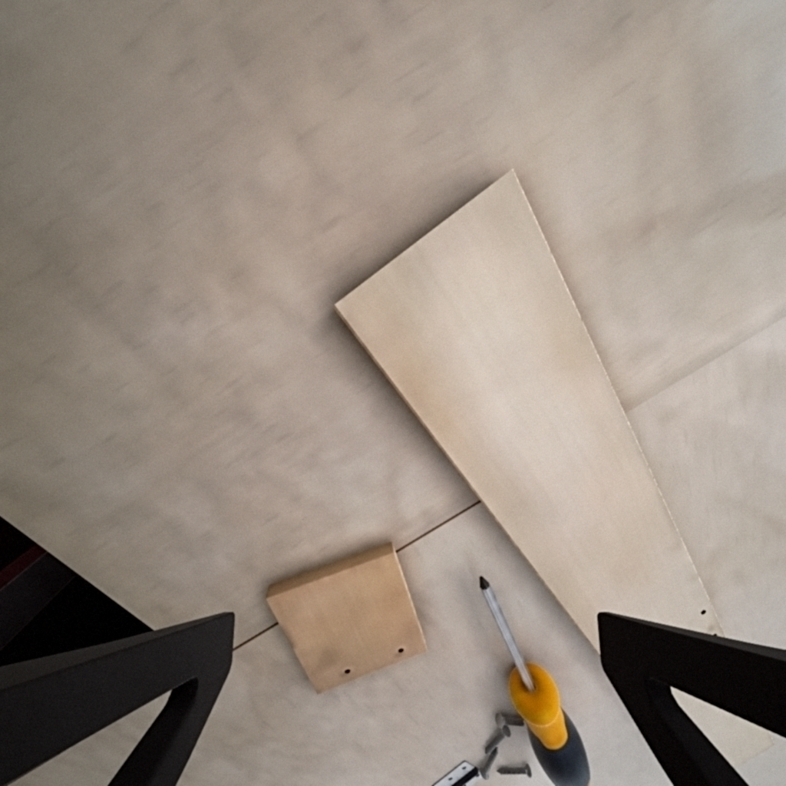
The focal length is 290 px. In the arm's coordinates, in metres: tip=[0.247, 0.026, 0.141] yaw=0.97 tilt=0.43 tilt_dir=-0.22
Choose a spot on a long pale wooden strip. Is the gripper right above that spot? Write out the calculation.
Long pale wooden strip: pixel (480, 301)
Going straight down, the gripper lands at: (381, 486)
Gap right in the picture ≈ 0.039 m
Gap up in the picture ≈ 0.090 m
Picture right, in the arm's axes = (cos(yaw), sin(yaw)) = (cos(0.97), sin(0.97)) = (0.565, 0.825)
Picture up, in the arm's axes = (-sin(yaw), cos(yaw)) = (-0.825, 0.565)
Move = gap right * picture right + gap up * picture up = 0.039 * (0.565, 0.825) + 0.090 * (-0.825, 0.565) = (-0.052, 0.083) m
Goal = tip + move = (0.247, 0.026) + (-0.052, 0.083) = (0.195, 0.109) m
Distance to move = sqrt((-0.052)^2 + 0.083^2) = 0.098 m
Lined up (within 0.02 m)? 0.098 >= 0.02, so no
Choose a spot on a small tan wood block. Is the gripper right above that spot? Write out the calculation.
Small tan wood block: pixel (347, 596)
Going straight down, the gripper lands at: (381, 486)
Gap right in the picture ≈ -0.020 m
Gap up in the picture ≈ -0.057 m
Picture right, in the arm's axes = (cos(yaw), sin(yaw)) = (cos(0.97), sin(0.97)) = (0.565, 0.825)
Picture up, in the arm's axes = (-sin(yaw), cos(yaw)) = (-0.825, 0.565)
Move = gap right * picture right + gap up * picture up = -0.020 * (0.565, 0.825) + (-0.057) * (-0.825, 0.565) = (0.036, -0.049) m
Goal = tip + move = (0.247, 0.026) + (0.036, -0.049) = (0.283, -0.023) m
Distance to move = sqrt(0.036^2 + (-0.049)^2) = 0.061 m
Lined up (within 0.02 m)? 0.061 >= 0.02, so no
